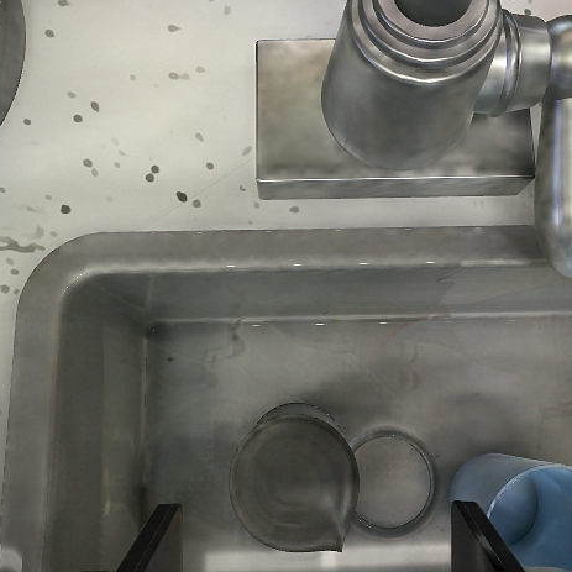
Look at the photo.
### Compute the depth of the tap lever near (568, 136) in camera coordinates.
Roughly 0.162 m.

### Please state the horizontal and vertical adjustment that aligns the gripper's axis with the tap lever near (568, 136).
Translate 0.071 m right and 0.105 m up.

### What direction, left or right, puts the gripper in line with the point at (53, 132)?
Easy: left.

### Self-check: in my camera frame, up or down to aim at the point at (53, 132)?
That's a move up.

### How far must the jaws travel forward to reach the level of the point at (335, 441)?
About 0.042 m.

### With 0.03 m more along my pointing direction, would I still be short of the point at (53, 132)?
Yes

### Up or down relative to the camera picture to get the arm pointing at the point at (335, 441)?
It's up.

